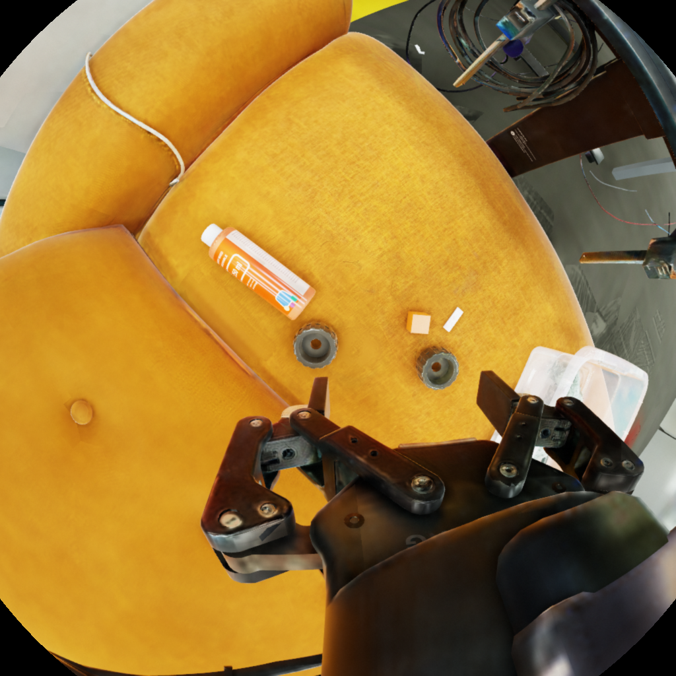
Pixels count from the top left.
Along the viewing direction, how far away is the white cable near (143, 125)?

22.9 cm

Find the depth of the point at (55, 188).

21.1 cm

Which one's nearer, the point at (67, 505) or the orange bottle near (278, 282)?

The point at (67, 505)

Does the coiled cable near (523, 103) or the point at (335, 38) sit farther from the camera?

The point at (335, 38)

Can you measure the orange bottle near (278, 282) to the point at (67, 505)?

32.2 cm

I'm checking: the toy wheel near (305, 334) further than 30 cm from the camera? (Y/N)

Y

